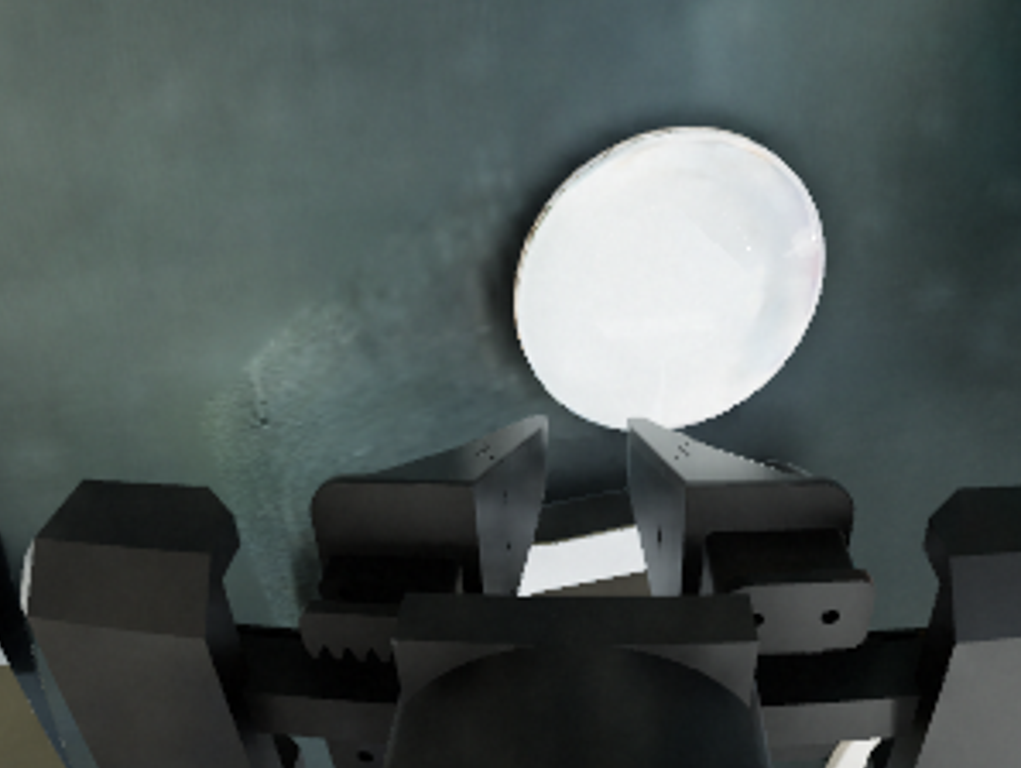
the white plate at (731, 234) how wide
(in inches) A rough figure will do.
4
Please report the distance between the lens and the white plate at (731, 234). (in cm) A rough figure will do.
27
